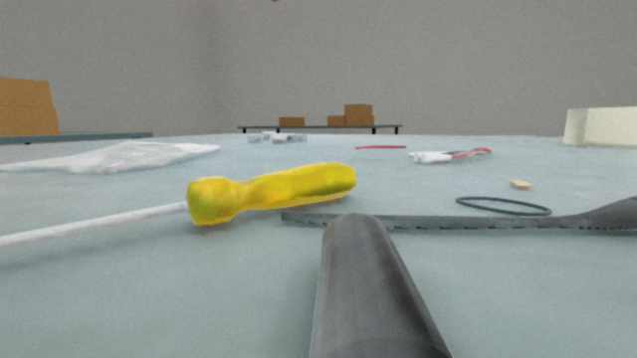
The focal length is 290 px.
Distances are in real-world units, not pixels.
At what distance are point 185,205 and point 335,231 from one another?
0.202ft

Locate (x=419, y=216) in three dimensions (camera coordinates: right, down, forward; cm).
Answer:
(3.4, 1.3, 9.8)

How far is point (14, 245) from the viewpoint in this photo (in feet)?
0.244

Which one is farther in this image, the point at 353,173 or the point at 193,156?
the point at 193,156

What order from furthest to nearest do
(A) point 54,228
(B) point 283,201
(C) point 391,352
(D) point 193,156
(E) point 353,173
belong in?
(D) point 193,156 > (E) point 353,173 > (B) point 283,201 > (A) point 54,228 > (C) point 391,352

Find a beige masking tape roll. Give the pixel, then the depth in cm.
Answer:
(587,133), 40.3 cm

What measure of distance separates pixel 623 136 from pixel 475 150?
0.875 ft

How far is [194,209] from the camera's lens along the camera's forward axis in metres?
0.097

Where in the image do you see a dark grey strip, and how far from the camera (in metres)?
(599, 218), 0.093 metres

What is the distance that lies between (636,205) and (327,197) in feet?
0.344

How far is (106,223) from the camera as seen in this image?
8.6cm

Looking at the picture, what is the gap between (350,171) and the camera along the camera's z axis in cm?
13.7

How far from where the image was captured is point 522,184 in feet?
0.517

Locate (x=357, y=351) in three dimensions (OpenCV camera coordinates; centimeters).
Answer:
(0.4, 1.8, 3.0)

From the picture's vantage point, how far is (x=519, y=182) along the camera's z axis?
16.3 cm

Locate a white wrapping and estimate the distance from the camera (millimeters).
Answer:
(115, 160), 248 millimeters

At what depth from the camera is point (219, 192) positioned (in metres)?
0.098

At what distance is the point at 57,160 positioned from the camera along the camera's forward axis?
265mm

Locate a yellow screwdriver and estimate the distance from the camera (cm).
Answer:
[216, 208], 9.7 cm

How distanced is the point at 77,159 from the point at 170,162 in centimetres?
8.1

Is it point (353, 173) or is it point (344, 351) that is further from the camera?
point (353, 173)
